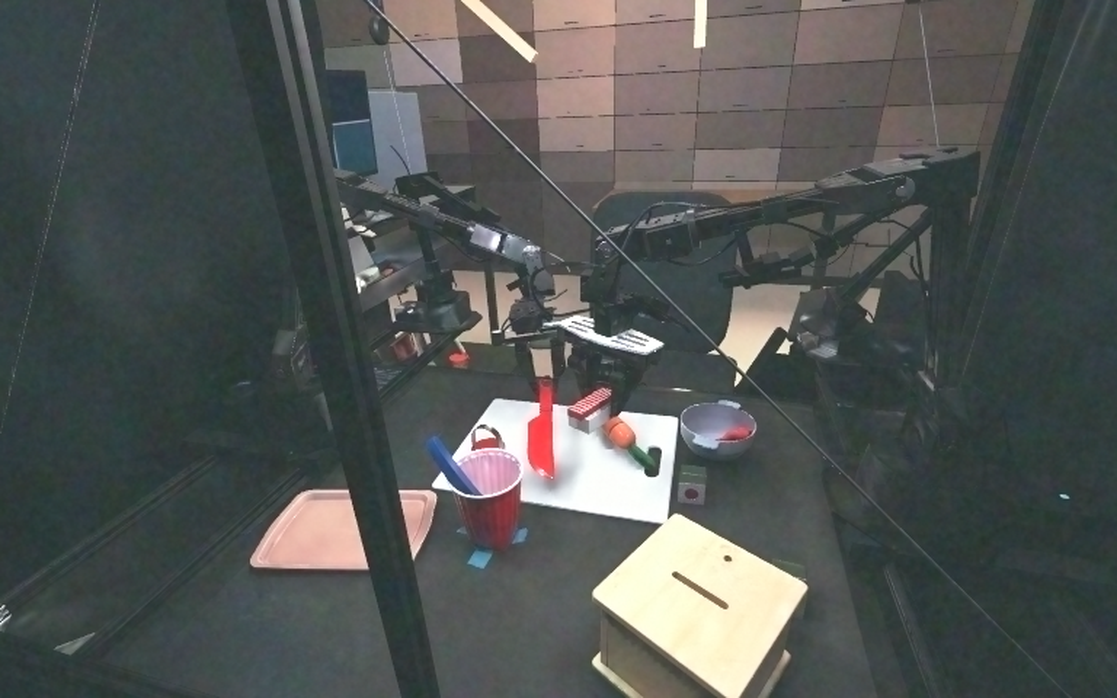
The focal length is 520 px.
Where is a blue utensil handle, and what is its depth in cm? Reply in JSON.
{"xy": [442, 461], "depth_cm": 64.6}
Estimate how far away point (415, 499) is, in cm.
78.5
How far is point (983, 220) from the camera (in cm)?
79.3
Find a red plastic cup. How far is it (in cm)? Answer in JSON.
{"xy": [486, 518], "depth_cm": 65.0}
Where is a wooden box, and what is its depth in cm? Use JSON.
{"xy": [659, 623], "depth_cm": 46.7}
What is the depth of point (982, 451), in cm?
80.5
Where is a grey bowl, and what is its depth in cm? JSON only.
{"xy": [698, 431], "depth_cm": 91.2}
